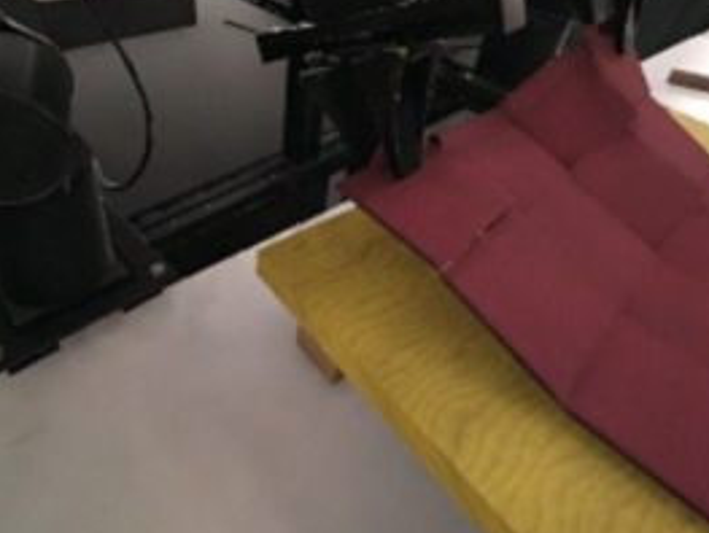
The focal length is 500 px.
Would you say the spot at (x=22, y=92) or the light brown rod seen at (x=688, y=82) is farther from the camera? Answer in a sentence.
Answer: Comparing the light brown rod seen at (x=688, y=82) and the spot at (x=22, y=92), the more distant object is the light brown rod seen at (x=688, y=82).
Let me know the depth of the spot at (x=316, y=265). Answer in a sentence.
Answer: From the lens, the spot at (x=316, y=265) is about 292 mm away.
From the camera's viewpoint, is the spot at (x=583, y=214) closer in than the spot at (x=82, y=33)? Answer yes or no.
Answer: Yes.
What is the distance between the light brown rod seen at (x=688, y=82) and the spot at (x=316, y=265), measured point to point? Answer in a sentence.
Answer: The distance separating the light brown rod seen at (x=688, y=82) and the spot at (x=316, y=265) is roughly 791 mm.
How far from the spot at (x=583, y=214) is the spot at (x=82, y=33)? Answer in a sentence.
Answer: The distance separating the spot at (x=82, y=33) and the spot at (x=583, y=214) is roughly 673 mm.
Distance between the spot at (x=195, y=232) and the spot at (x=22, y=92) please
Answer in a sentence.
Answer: In the real scene, the spot at (x=195, y=232) and the spot at (x=22, y=92) are separated by 252 mm, point to point.
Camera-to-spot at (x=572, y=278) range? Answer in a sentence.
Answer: The estimated depth of the spot at (x=572, y=278) from the camera is 287 mm.
